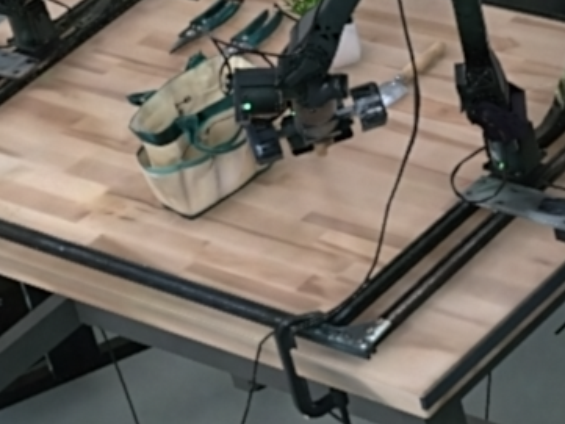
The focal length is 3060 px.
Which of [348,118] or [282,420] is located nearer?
[348,118]

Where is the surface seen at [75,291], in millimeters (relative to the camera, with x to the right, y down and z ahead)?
(-276, 107, 4086)

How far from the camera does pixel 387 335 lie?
379.4 cm

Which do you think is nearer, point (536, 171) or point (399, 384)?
point (399, 384)

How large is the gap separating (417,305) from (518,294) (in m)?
0.13

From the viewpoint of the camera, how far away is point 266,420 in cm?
519.9

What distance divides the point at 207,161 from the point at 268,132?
11.1cm

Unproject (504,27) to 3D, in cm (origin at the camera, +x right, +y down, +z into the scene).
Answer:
(31.7, -26.4, 435.8)

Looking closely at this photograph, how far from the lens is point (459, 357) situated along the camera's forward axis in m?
3.73

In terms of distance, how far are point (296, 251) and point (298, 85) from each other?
0.24m

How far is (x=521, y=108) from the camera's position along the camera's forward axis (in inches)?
154.79

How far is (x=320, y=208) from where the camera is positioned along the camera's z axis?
407.4 cm

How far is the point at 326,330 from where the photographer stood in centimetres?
381.0

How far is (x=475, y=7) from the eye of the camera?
12.593 feet

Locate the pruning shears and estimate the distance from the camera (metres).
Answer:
(208, 24), 4.532 metres

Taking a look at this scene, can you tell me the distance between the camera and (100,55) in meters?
4.56

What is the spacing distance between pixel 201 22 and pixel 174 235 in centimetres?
55.0

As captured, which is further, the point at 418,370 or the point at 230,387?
the point at 230,387
